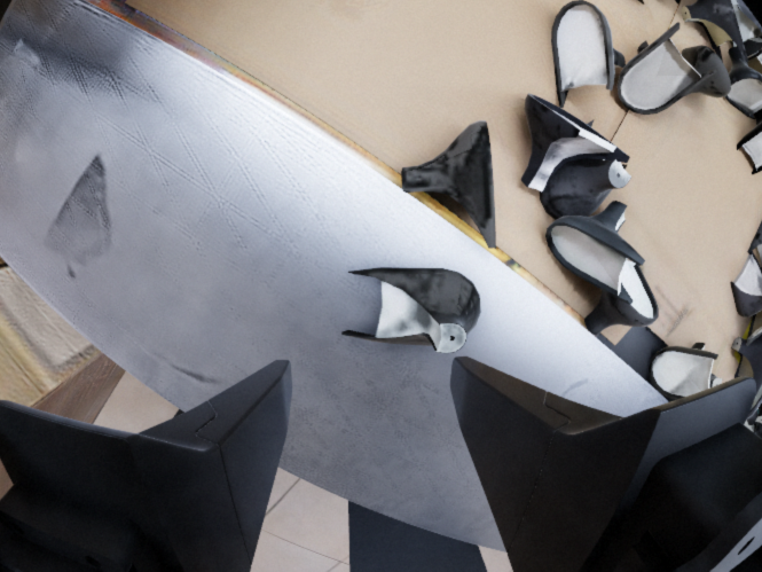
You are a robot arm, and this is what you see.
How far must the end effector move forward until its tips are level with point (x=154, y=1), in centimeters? Roughly 12.2cm.
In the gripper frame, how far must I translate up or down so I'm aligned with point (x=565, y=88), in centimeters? Go 11.5cm up.
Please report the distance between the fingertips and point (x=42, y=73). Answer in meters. Around 0.274m to point (x=42, y=73).
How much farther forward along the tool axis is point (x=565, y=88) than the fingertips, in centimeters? Point (x=565, y=88): 11.7cm.
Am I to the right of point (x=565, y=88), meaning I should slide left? No
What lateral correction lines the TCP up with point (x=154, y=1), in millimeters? 132mm left, roughly.
